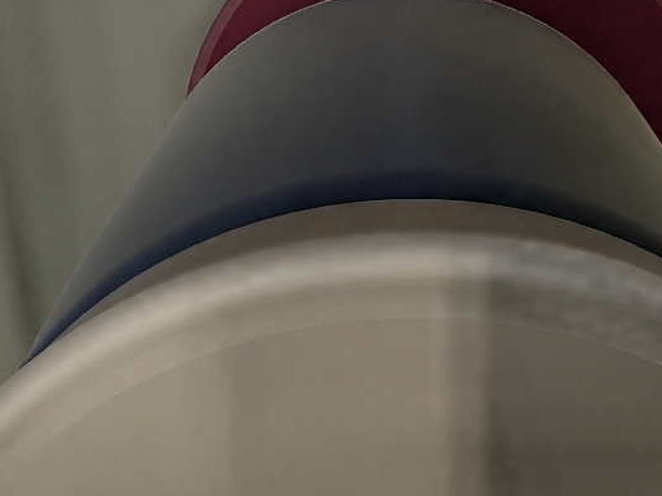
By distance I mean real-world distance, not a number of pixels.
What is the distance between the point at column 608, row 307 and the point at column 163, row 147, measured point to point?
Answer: approx 0.074 m
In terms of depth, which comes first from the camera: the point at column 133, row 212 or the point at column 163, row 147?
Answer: The point at column 133, row 212 sits closer.
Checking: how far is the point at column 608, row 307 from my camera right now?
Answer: Roughly 0.077 m from the viewpoint.
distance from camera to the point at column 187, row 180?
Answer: About 0.113 m.
